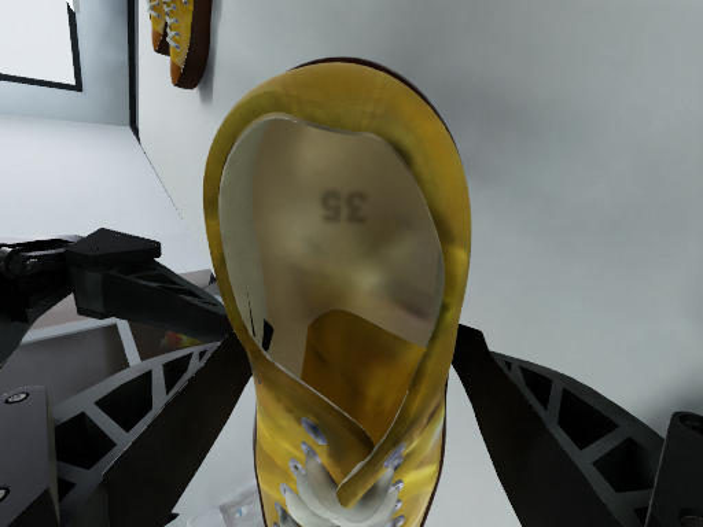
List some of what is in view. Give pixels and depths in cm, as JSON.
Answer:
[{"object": "yellow sneaker", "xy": [323, 236], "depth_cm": 10.7}]

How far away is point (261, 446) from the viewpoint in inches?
4.99

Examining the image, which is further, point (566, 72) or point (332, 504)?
point (566, 72)

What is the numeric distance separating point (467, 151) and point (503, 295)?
0.383 ft

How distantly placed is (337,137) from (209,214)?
0.145 ft

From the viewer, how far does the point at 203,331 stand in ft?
0.553

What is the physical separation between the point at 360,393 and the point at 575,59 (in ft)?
0.802

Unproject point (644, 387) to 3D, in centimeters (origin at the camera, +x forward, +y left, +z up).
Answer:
(20.8, -17.9, -7.6)

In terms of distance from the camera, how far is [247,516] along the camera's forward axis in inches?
52.85

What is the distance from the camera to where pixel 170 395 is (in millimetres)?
73

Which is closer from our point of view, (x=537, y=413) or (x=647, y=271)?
(x=537, y=413)

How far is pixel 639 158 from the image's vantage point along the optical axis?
7.68 inches

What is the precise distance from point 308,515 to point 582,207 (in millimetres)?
227

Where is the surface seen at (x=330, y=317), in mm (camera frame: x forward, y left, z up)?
(86, 5, -14)

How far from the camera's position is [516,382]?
81mm

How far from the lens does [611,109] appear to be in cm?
20.1

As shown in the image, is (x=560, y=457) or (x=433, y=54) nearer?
(x=560, y=457)

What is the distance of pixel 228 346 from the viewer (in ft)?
0.321
